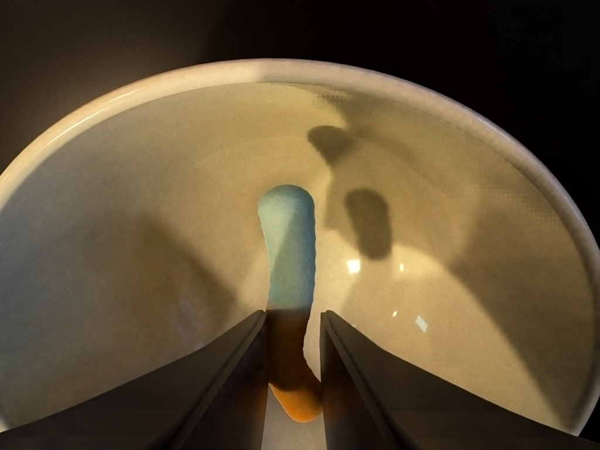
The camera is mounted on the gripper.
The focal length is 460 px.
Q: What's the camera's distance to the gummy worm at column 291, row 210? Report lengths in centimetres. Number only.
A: 8.9
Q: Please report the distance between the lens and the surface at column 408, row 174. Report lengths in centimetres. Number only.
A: 11.0
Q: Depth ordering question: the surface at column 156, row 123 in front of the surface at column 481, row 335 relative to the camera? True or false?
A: true
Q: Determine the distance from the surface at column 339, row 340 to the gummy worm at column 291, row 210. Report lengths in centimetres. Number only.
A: 2.9
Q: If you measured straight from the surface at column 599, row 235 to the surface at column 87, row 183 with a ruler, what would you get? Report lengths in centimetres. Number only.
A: 14.2
